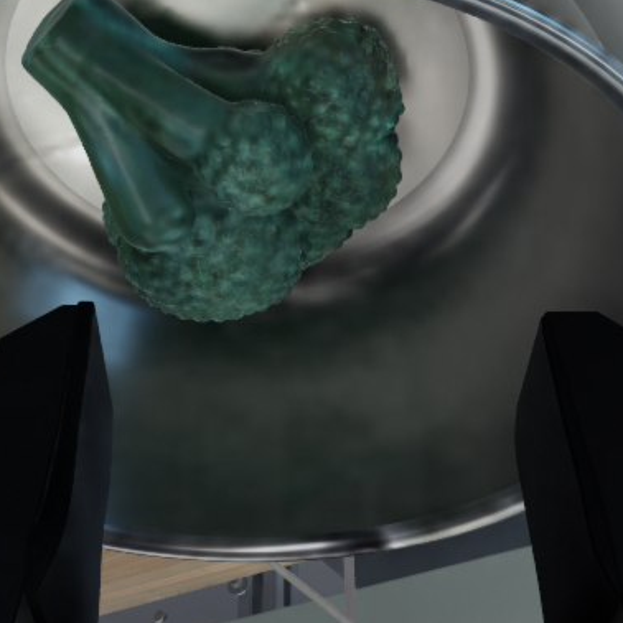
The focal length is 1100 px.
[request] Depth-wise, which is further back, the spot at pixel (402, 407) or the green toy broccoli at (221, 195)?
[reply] the spot at pixel (402, 407)
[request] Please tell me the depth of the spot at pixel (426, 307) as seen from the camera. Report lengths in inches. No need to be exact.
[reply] 8 in
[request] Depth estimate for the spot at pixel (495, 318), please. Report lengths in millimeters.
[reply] 181 mm
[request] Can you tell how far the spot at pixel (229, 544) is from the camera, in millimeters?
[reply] 183 mm
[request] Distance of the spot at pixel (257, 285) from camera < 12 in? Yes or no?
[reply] yes
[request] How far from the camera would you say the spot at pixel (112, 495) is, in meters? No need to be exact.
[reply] 0.18 m
